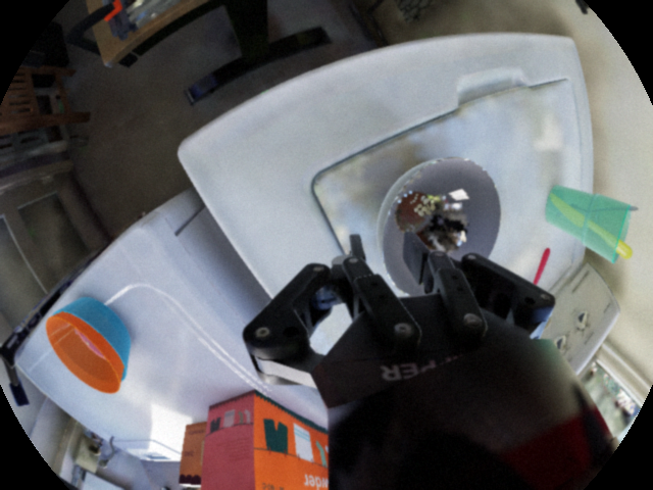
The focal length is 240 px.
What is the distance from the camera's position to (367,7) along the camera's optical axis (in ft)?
2.362

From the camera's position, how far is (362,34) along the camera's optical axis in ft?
2.794

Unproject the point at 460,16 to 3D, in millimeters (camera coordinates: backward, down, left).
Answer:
(-414, -670, -394)

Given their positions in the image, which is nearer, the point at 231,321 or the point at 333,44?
the point at 231,321

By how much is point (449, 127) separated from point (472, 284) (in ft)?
0.563

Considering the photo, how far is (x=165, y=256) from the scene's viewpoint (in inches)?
7.82

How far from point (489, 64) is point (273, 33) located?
1.043 m

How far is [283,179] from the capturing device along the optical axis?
0.198m

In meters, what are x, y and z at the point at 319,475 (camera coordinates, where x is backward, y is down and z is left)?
(-0.261, 0.358, 0.010)

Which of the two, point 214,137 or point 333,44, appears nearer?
point 214,137

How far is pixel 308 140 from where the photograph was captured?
0.621 ft

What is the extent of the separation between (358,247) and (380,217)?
0.044 metres

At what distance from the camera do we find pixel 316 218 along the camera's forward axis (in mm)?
218

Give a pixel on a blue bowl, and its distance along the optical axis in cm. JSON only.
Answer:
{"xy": [99, 312], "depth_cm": 18.1}

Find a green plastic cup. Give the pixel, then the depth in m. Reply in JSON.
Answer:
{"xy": [593, 212], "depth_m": 0.182}

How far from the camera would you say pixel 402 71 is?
177 millimetres

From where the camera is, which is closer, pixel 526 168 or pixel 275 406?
pixel 526 168

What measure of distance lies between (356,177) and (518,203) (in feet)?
0.780

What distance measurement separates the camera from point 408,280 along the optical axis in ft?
0.700

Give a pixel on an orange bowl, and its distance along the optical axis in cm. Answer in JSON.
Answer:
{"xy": [88, 363], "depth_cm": 18.6}
